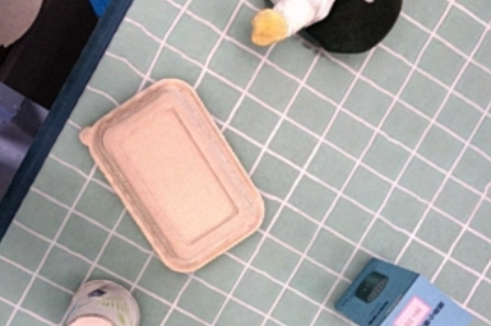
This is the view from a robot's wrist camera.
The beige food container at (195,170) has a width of 11 cm.
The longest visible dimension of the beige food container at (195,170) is 16 cm.
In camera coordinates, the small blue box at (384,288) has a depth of 40 cm.
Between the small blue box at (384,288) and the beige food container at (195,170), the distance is 22 cm.
